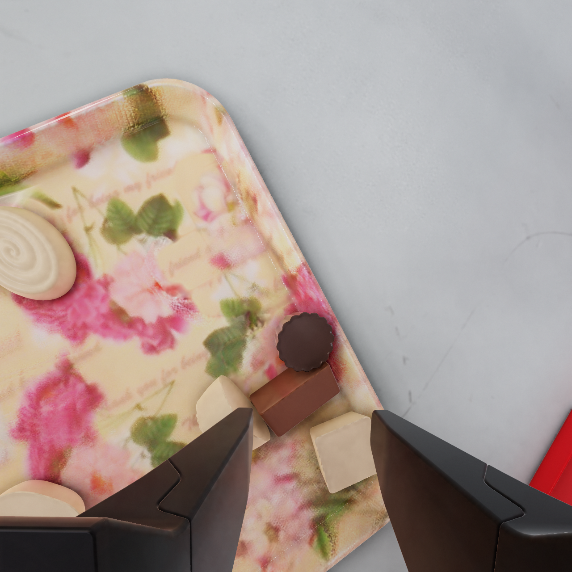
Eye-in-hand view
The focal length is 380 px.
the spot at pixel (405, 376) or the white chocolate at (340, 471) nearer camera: the white chocolate at (340, 471)
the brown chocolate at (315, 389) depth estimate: 15.9 cm
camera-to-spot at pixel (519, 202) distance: 21.7 cm
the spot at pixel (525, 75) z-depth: 21.7 cm
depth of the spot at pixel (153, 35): 16.6 cm
